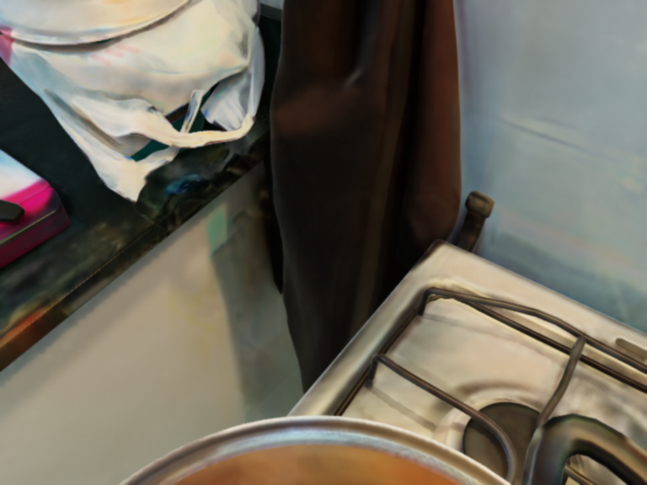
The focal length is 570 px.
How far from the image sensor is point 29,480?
548 mm

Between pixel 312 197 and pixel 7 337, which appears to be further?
pixel 312 197

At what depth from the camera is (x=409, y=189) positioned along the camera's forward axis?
467 millimetres

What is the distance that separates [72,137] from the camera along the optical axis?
1.437 ft

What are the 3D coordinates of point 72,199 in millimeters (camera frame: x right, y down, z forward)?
(-230, -39, 524)

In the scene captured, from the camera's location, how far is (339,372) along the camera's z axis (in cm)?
40.4

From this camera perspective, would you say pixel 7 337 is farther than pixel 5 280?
No

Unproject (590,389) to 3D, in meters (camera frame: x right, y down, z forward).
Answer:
(0.188, 0.104, 0.403)

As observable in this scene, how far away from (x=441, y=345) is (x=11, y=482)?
415 mm

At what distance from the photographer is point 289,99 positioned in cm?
45.2

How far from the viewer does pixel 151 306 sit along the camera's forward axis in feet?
1.927

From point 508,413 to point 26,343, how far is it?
35.1cm

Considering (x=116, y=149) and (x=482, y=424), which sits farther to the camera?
(x=116, y=149)

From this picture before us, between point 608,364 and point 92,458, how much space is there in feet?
1.700

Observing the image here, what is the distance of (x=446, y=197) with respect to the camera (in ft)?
1.496

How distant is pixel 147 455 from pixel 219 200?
0.341 m

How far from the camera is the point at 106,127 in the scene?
0.425 metres
